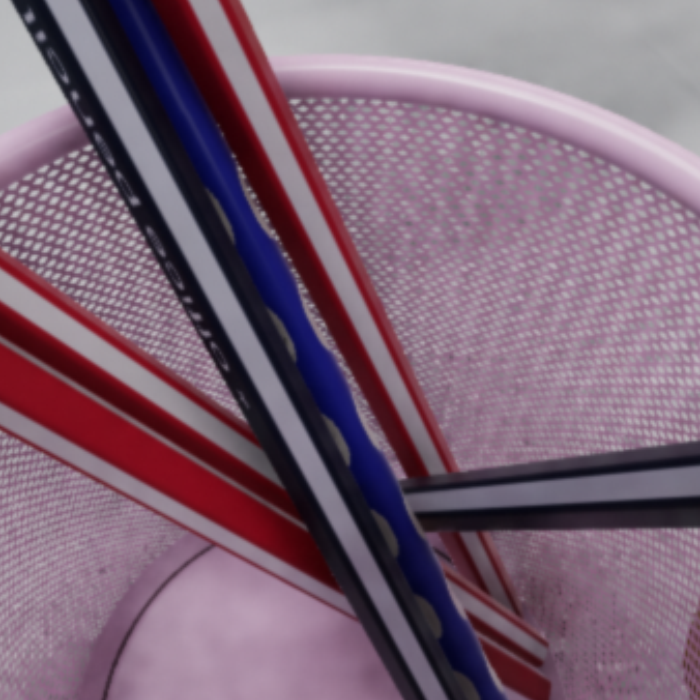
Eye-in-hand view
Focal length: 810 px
For the spot at (624, 139) versus the spot at (357, 659), the deeper object is the spot at (357, 659).
For the spot at (158, 653) versus the spot at (166, 272), the deeper object is the spot at (158, 653).
For the spot at (334, 628) versus the spot at (245, 88), the deeper object is the spot at (334, 628).
